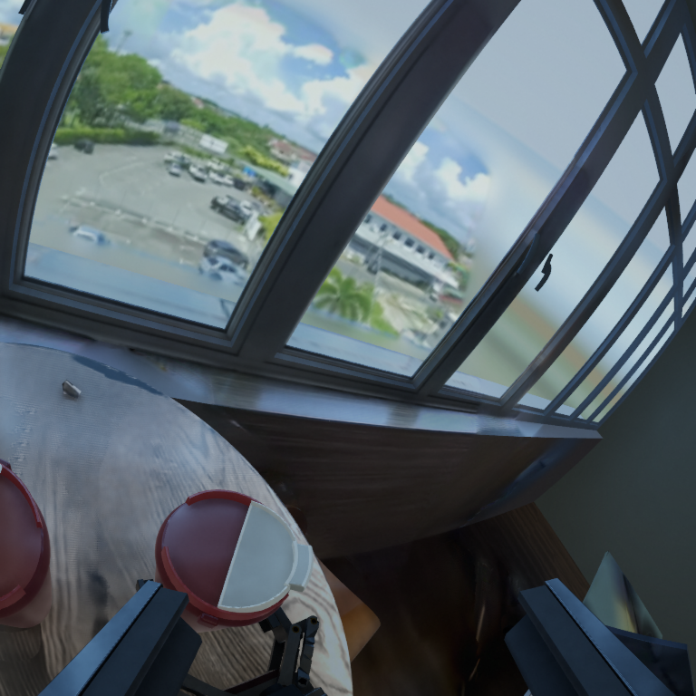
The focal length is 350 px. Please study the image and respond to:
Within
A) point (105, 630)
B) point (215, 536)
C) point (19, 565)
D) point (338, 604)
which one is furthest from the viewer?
point (338, 604)

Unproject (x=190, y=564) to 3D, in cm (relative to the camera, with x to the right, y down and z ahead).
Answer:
(-8.6, 11.9, 15.6)

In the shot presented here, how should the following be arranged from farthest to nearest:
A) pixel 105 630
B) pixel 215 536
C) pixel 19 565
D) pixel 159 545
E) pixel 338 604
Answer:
pixel 338 604 → pixel 215 536 → pixel 159 545 → pixel 19 565 → pixel 105 630

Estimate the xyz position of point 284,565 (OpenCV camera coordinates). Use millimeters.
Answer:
(-37, 125, 175)

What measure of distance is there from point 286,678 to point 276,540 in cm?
11.4

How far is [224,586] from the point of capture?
15.2cm

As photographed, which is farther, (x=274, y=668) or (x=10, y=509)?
(x=274, y=668)

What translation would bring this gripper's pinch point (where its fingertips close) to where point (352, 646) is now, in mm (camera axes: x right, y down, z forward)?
(10, 619, 529)

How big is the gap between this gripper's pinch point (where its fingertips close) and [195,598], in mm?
112

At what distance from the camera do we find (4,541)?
9.4cm

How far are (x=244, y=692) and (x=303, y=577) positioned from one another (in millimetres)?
110

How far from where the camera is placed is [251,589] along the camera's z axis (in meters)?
0.156

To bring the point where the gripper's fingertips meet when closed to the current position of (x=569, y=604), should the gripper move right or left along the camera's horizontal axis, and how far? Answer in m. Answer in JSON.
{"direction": "right", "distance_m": 0.050}

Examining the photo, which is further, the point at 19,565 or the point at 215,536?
the point at 215,536

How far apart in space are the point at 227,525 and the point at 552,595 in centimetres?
18.6

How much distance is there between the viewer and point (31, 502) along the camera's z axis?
0.116m

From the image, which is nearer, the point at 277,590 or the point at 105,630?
the point at 105,630

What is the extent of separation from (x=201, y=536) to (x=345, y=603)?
0.746 meters

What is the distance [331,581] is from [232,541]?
2.417 feet

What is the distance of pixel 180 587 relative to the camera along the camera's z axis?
13.8 centimetres

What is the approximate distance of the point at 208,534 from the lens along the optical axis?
17.8 cm

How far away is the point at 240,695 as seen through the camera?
14.3 centimetres

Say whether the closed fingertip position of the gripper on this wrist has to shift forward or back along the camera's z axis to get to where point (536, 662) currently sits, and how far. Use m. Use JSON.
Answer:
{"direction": "back", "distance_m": 0.031}

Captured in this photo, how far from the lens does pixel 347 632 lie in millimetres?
637

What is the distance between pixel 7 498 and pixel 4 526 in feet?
0.054

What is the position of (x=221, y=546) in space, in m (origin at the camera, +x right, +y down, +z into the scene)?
(-0.074, 0.116, 0.176)

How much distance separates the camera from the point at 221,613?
13.7 centimetres
